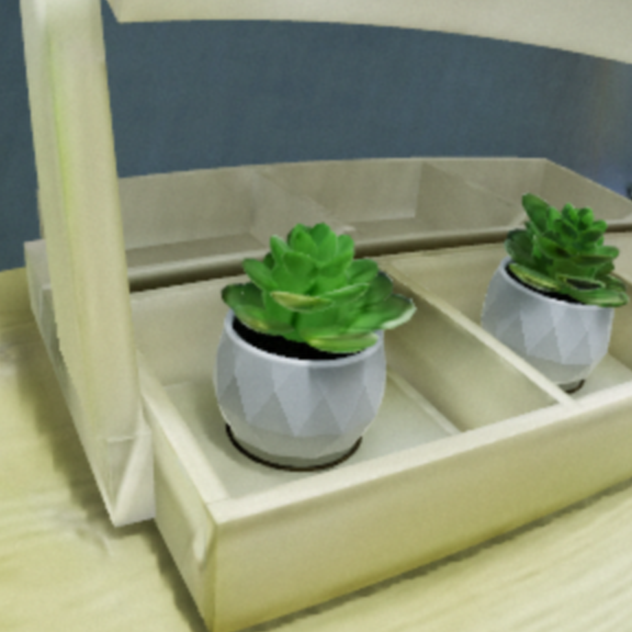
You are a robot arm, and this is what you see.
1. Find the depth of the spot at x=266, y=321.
22.9 centimetres
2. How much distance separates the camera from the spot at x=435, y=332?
28.6 centimetres
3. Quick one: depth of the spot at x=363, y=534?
19.4 centimetres
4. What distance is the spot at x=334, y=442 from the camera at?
23.9 centimetres
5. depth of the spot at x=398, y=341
31.1 centimetres
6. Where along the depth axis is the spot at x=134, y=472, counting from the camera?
20.9 centimetres
